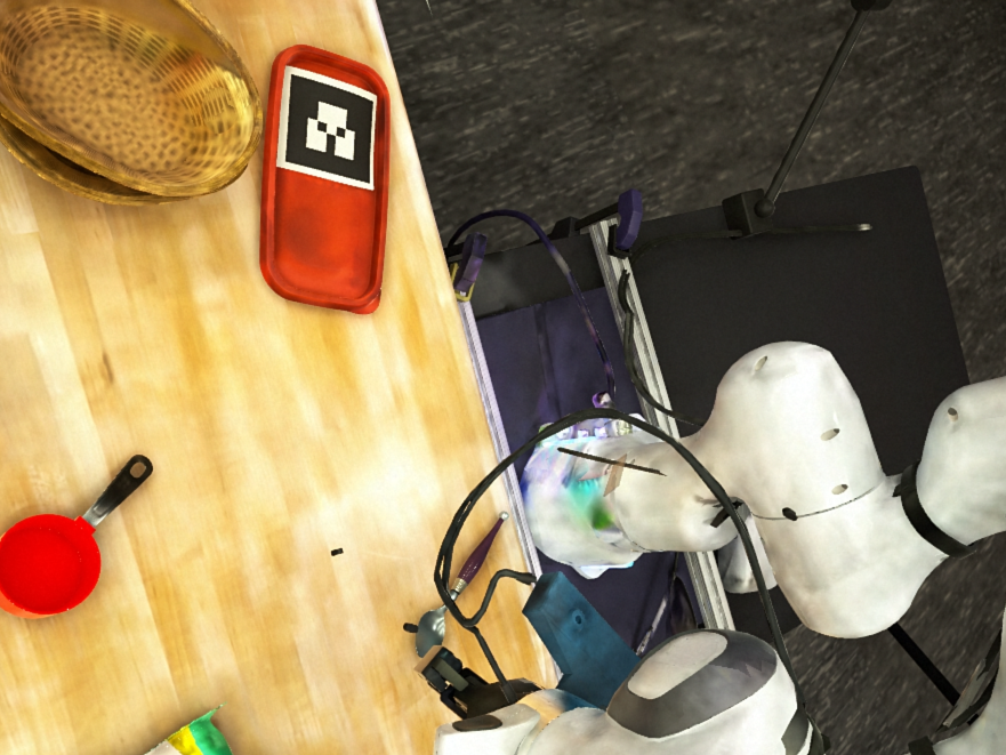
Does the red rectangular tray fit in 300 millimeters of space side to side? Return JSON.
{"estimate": true}
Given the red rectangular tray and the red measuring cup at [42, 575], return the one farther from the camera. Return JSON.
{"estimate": "red rectangular tray"}
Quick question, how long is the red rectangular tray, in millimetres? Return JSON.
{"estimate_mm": 244}
